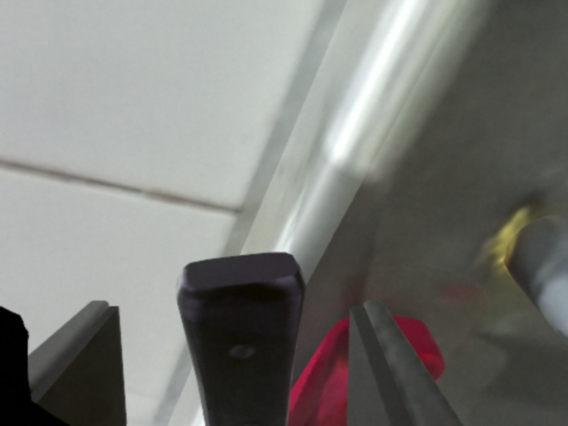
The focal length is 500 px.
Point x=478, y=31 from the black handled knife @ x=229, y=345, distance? 0.095 m.
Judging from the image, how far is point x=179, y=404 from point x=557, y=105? 0.202 m.
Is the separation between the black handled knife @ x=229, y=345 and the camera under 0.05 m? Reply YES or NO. NO.
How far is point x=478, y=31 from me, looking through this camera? 0.119 m.
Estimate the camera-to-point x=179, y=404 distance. 0.241 m.
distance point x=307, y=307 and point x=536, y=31 0.102 m.
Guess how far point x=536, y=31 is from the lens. 0.122 m.
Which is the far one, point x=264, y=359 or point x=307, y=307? Point x=307, y=307.
